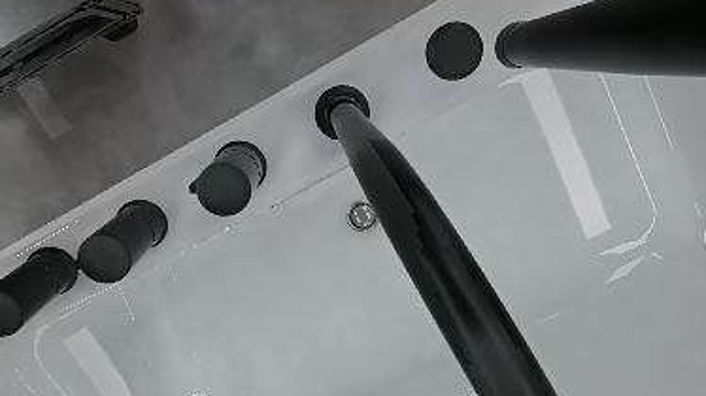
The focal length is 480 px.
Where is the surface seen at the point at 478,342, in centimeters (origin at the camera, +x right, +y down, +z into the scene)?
(3.9, 4.5, 15.5)

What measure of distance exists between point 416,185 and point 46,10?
1.645 ft

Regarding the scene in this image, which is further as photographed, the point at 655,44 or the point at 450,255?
the point at 450,255

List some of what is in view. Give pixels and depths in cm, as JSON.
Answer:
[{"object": "hand shower", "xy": [678, 29], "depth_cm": 12.8}, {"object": "knob", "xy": [233, 165], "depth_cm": 32.7}]

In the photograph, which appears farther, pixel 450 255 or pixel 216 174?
pixel 216 174

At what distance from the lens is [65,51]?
625 mm

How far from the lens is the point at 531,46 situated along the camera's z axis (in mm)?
223

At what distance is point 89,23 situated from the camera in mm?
620

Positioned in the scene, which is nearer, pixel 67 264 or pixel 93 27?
pixel 67 264

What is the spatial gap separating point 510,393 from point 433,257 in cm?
4.7

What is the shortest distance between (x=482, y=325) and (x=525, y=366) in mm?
18

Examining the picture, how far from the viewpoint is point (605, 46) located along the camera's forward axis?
16.2cm

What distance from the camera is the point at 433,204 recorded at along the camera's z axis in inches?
6.96

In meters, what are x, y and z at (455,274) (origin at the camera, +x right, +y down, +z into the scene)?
(0.033, 0.025, 0.160)

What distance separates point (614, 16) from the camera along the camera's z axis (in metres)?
0.156

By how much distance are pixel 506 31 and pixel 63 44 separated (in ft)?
1.976

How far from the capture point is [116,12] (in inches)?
23.71

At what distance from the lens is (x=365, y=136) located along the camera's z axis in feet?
0.746
